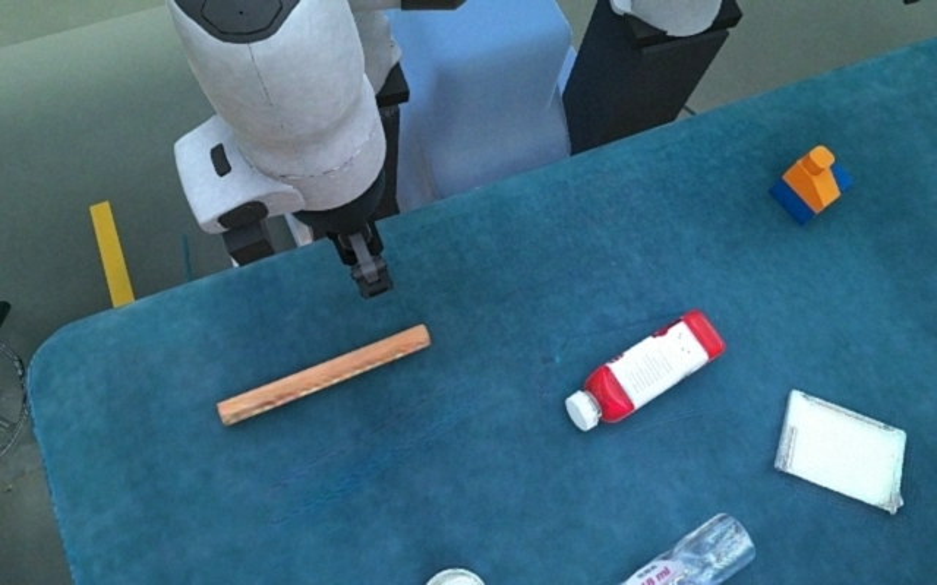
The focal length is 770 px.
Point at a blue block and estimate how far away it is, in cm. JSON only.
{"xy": [794, 208], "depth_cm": 100.6}
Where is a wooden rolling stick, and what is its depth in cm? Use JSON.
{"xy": [394, 351], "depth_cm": 87.0}
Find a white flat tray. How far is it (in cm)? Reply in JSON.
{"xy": [861, 473], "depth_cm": 89.6}
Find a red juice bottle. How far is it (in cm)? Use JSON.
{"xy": [609, 397], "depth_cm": 84.3}
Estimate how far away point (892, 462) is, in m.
0.90
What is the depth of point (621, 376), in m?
0.85
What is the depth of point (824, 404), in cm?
92.2
